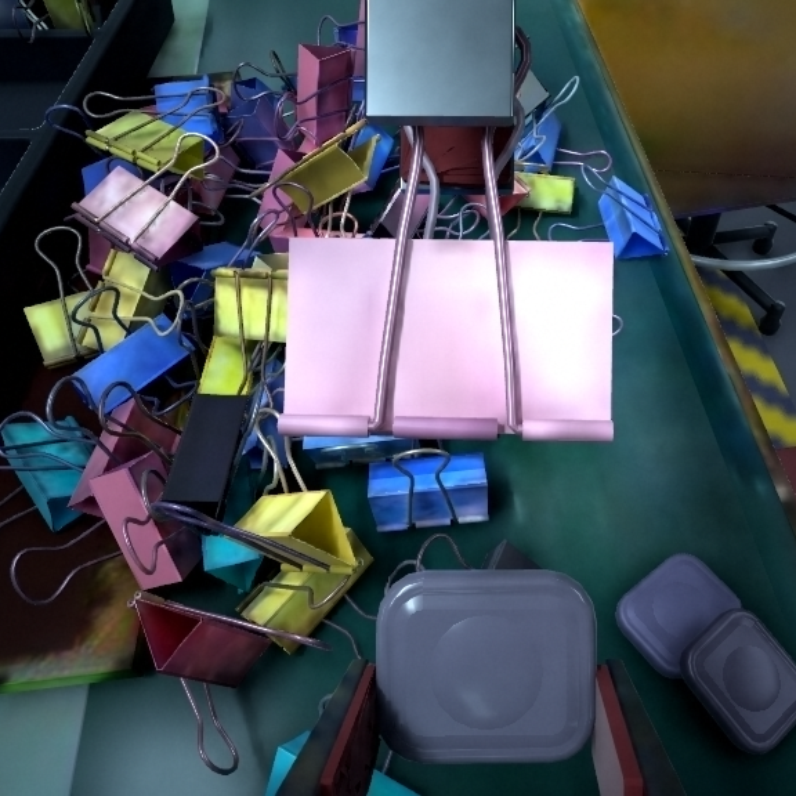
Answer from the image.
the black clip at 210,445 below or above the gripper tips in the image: above
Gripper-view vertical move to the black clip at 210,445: up
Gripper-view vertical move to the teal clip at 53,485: up
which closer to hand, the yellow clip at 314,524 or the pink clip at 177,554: the yellow clip
